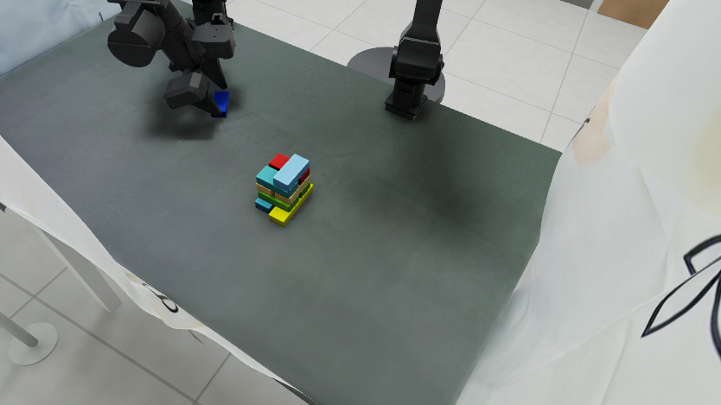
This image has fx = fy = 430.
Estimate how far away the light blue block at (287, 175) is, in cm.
64.5
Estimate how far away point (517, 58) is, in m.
2.339
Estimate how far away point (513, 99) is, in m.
2.108
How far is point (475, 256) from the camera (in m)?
0.643
